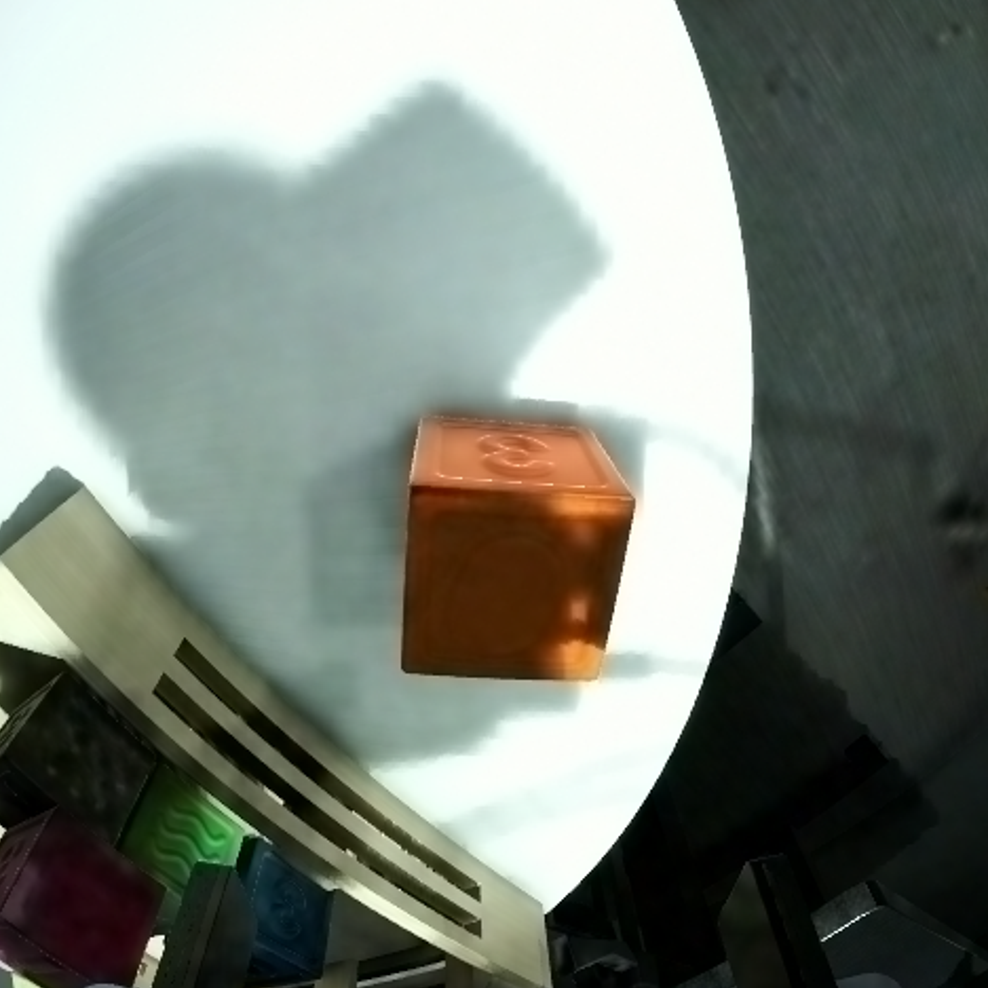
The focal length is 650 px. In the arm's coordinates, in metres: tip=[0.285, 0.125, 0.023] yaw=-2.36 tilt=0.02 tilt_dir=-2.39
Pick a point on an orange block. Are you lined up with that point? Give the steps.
Orange block: at (509, 577)
Spot straight below the gripper: (479, 654)
Gap right in the image ≈ 0.007 m
Gap up in the image ≈ 0.023 m
Image right, in the arm's axes = (cos(yaw), sin(yaw)) = (cos(-2.36), sin(-2.36)) = (-0.710, -0.704)
Image up, in the arm's axes = (-sin(yaw), cos(yaw)) = (0.704, -0.710)
Move = gap right · image right + gap up · image up = 0.007 · (-0.710, -0.704) + 0.023 · (0.704, -0.710) = (0.011, -0.021) m
Target = tip + move = (0.285, 0.125) + (0.011, -0.021) = (0.296, 0.104) m
Distance to move = √(0.011² + (-0.021)²) = 0.024 m
Lined up (within 0.02 m)? 0.024 ≥ 0.02, so no
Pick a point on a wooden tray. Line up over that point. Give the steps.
Wooden tray: at (402, 866)
Spot straight below the gripper: (479, 654)
Gap right in the image ≈ -0.029 m
Gap up in the image ≈ -0.127 m
Image right, in the arm's axes = (cos(yaw), sin(yaw)) = (cos(-2.36), sin(-2.36)) = (-0.710, -0.704)
Image up, in the arm's axes = (-sin(yaw), cos(yaw)) = (0.704, -0.710)
Move = gap right · image right + gap up · image up = -0.029 · (-0.710, -0.704) + (-0.127) · (0.704, -0.710) = (-0.069, 0.111) m
Target = tip + move = (0.285, 0.125) + (-0.069, 0.111) = (0.216, 0.236) m
Distance to move = √((-0.069)² + 0.111²) = 0.131 m
Lined up before moving (within 0.02 m)? 0.131 ≥ 0.02, so no
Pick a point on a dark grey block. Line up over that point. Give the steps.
Dark grey block: at (79, 756)
Spot straight below the gripper: (479, 654)
Gap right in the image ≈ -0.152 m
Gap up in the image ≈ -0.076 m
Image right, in the arm's axes = (cos(yaw), sin(yaw)) = (cos(-2.36), sin(-2.36)) = (-0.710, -0.704)
Image up, in the arm's axes = (-sin(yaw), cos(yaw)) = (0.704, -0.710)
Move = gap right · image right + gap up · image up = -0.152 · (-0.710, -0.704) + (-0.076) · (0.704, -0.710) = (0.054, 0.161) m
Target = tip + move = (0.285, 0.125) + (0.054, 0.161) = (0.339, 0.286) m
Distance to move = √(0.054² + 0.161²) = 0.170 m
Lined up before moving (within 0.02 m)? 0.170 ≥ 0.02, so no
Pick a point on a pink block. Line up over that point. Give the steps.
Pink block: at (53, 925)
Spot straight below the gripper: (479, 654)
Gap right in the image ≈ -0.139 m
Gap up in the image ≈ -0.093 m
Image right, in the arm's axes = (cos(yaw), sin(yaw)) = (cos(-2.36), sin(-2.36)) = (-0.710, -0.704)
Image up, in the arm's axes = (-sin(yaw), cos(yaw)) = (0.704, -0.710)
Move = gap right · image right + gap up · image up = -0.139 · (-0.710, -0.704) + (-0.093) · (0.704, -0.710) = (0.033, 0.164) m
Target = tip + move = (0.285, 0.125) + (0.033, 0.164) = (0.318, 0.289) m
Distance to move = √(0.033² + 0.164²) = 0.167 m
Lined up before moving (within 0.02 m)? 0.167 ≥ 0.02, so no
